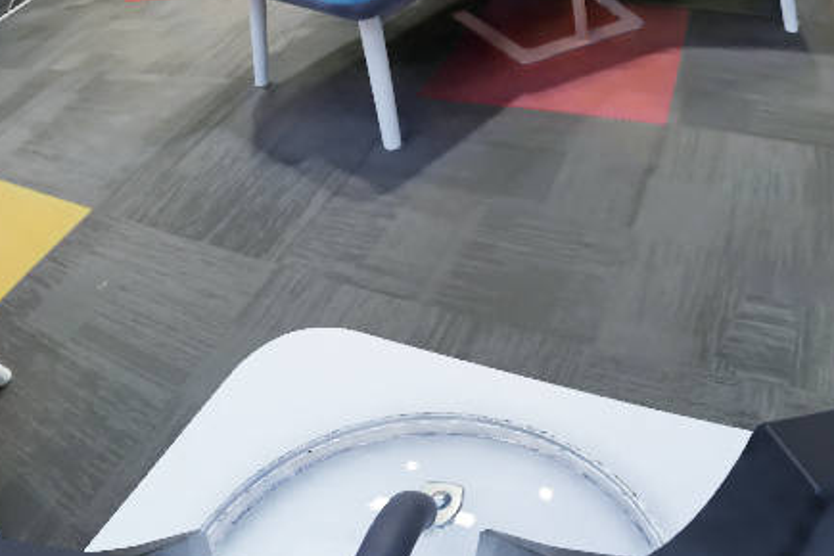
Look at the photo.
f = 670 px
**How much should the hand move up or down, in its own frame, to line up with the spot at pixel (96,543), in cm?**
The up/down offset of the spot at pixel (96,543) from the tool axis, in the end effector's frame, is 7.9 cm down.

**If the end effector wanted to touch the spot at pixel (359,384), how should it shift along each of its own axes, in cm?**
Using the gripper's own axes, the move from the fingertips to the spot at pixel (359,384) is 0.6 cm right, 3.5 cm down and 11.4 cm forward.

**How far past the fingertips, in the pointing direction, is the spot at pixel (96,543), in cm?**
Looks like 5.8 cm.

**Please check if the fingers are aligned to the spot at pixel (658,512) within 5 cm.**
no

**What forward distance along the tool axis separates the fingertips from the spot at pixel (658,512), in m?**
Roughly 0.035 m.

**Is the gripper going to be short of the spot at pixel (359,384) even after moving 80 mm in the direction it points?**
yes

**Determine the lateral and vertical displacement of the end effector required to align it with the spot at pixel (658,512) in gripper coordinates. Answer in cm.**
It's 10.4 cm right and 3.6 cm down in the gripper's frame.

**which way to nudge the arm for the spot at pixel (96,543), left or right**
Left, as far as I can tell.

